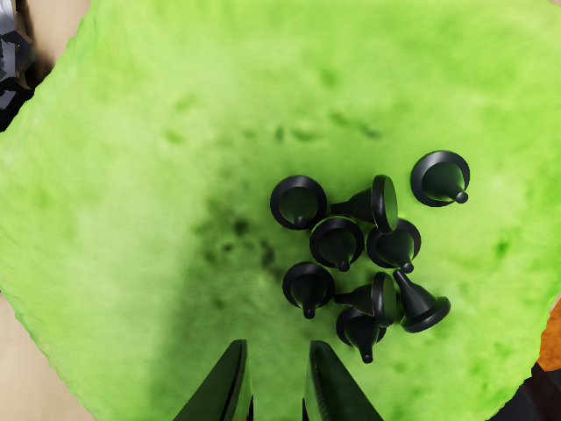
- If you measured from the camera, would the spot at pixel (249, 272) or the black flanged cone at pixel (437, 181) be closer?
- The black flanged cone at pixel (437, 181).
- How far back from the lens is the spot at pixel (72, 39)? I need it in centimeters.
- 10.8 cm.
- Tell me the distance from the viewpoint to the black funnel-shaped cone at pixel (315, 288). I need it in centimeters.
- 11.4 cm.
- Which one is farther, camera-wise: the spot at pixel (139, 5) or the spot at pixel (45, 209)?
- The spot at pixel (45, 209).
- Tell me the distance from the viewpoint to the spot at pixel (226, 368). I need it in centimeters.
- 7.8 cm.
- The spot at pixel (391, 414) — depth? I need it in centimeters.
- 14.2 cm.
